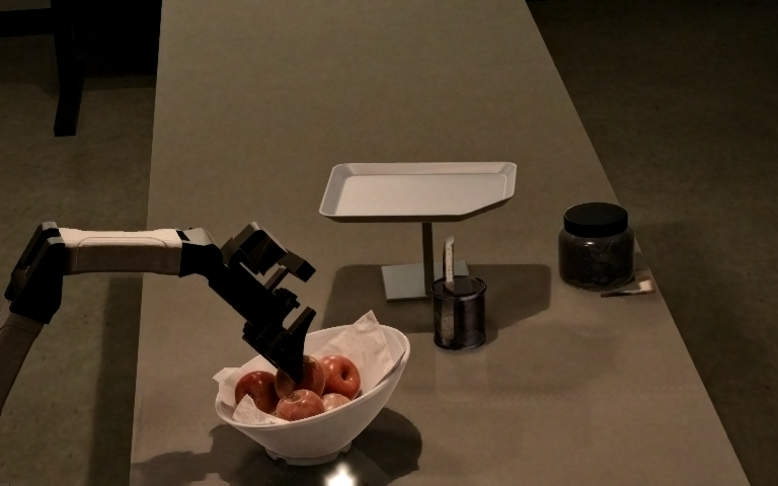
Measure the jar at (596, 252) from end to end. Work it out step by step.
Physical size: about 16.7 cm
Edge pixels: (596, 202), (596, 289)
Size in pixels = 289 - 202 = 87 px
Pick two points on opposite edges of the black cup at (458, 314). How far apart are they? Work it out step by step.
Physical size: about 13.8 cm
Edge pixels: (458, 275), (458, 351)
Size in pixels = 351 - 275 = 76 px
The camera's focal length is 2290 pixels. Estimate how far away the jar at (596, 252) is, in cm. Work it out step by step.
Depth = focal length * physical size / size in pixels = 2290 * 16.7 / 87 = 439.6 cm
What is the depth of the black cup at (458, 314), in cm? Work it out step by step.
Depth = focal length * physical size / size in pixels = 2290 * 13.8 / 76 = 415.8 cm
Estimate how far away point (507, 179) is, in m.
4.016
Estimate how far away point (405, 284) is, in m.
4.180
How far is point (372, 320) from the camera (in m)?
3.684
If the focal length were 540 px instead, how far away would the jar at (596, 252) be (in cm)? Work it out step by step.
Depth = focal length * physical size / size in pixels = 540 * 16.7 / 87 = 103.7 cm
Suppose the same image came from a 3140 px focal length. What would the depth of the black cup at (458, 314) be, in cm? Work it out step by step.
Depth = focal length * physical size / size in pixels = 3140 * 13.8 / 76 = 570.2 cm
